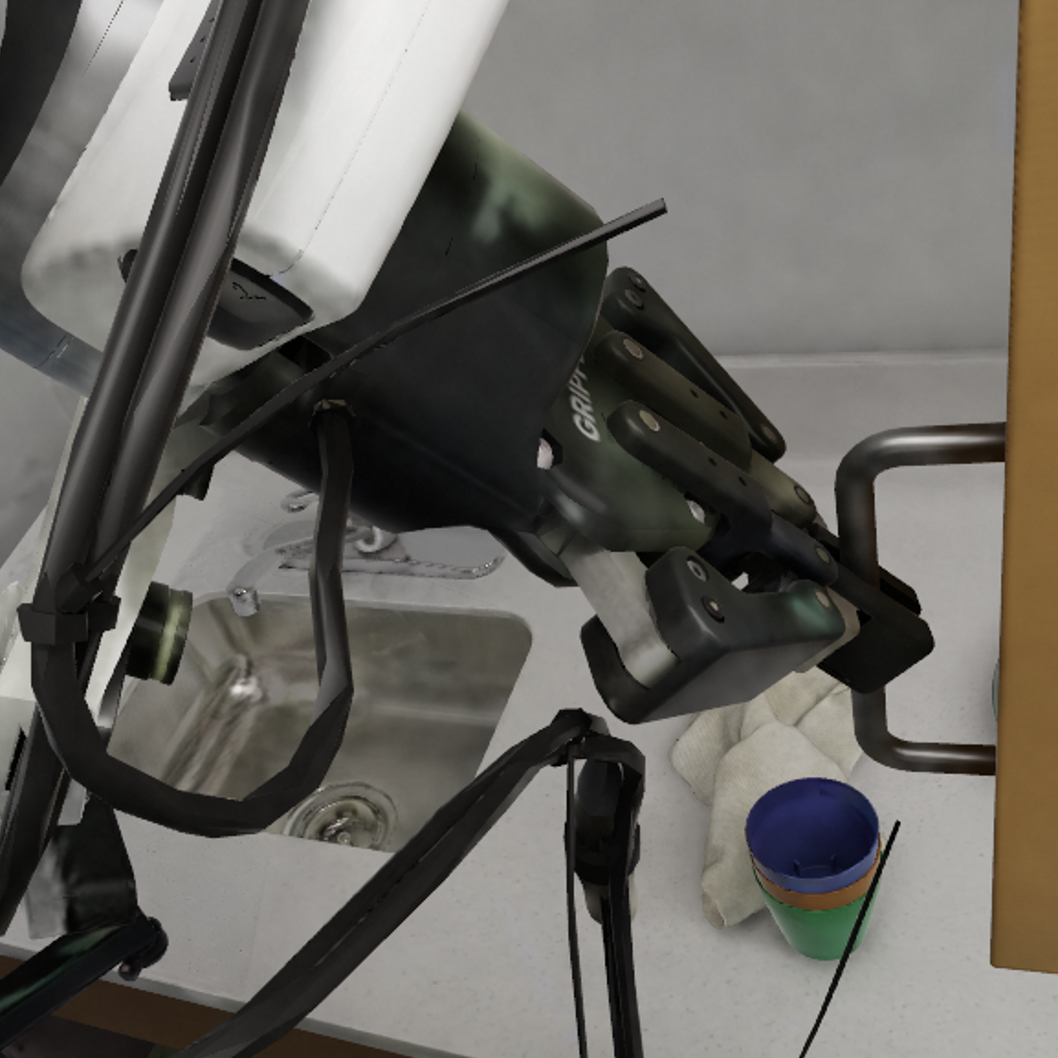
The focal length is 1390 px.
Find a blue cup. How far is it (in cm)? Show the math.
Location: (807, 827)
Edges: (746, 835), (877, 835)
Size in pixels = 877 - 746 = 131 px
Actual size: about 7.7 cm
Depth = focal length * actual size / size in pixels = 1390 * 7.7 / 131 = 81.7 cm
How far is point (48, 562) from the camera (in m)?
0.148
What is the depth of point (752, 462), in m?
0.306
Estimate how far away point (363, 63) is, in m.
0.172
